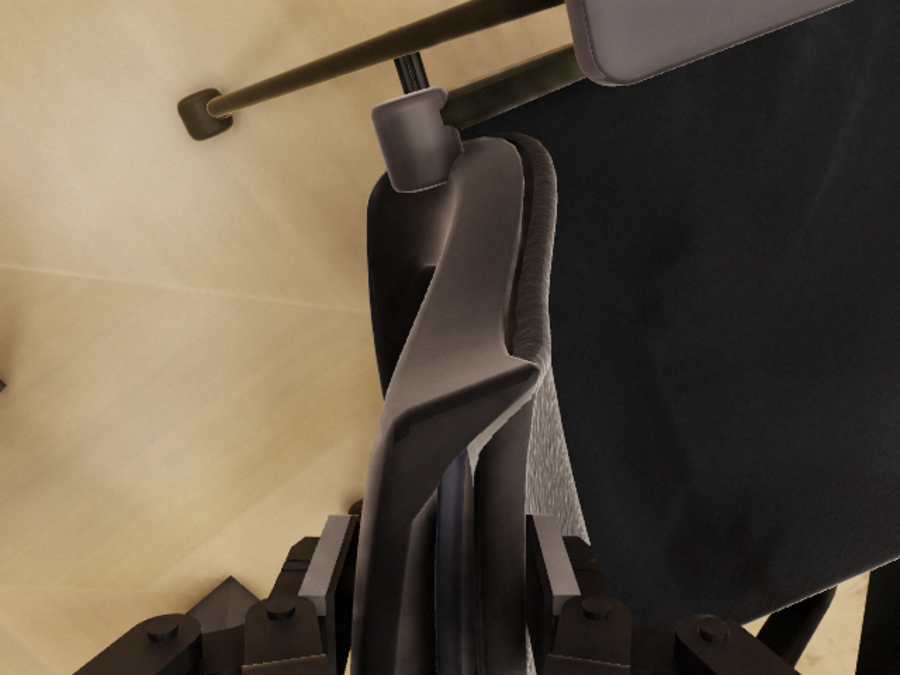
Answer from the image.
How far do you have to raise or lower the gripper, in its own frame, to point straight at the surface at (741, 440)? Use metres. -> It's 0.104 metres down in the gripper's frame.
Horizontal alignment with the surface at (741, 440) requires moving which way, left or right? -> The surface at (741, 440)? right.
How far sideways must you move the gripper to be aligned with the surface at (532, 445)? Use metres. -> Probably 0.030 metres right.
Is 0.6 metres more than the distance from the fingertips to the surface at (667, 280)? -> yes
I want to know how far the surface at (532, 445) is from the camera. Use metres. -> Maybe 0.266 metres.
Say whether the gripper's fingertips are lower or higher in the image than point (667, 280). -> The gripper's fingertips are lower in the image.
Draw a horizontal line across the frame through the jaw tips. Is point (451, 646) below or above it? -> In the frame, point (451, 646) is below the jaw tips.
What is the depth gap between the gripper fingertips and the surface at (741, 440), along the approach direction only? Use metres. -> Looks like 0.368 metres.
